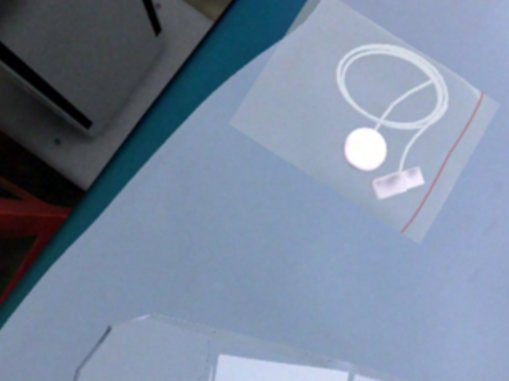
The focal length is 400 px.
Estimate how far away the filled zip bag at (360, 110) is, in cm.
26.7
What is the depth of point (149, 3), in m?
0.588
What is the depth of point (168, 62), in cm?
72.2
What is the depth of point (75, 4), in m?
0.462
